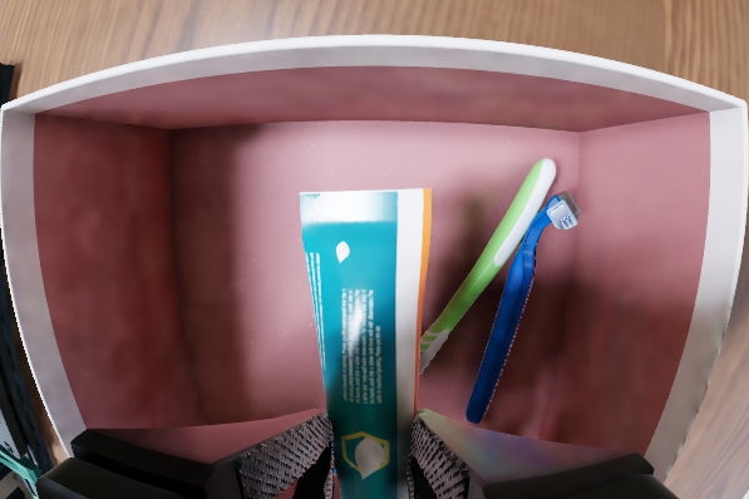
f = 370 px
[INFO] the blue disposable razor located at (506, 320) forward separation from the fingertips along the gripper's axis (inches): 1.5
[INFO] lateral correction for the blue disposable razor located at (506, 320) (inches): 2.0 to the right
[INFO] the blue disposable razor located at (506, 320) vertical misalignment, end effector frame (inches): 0.9 up
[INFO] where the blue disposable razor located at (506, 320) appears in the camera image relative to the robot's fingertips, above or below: above
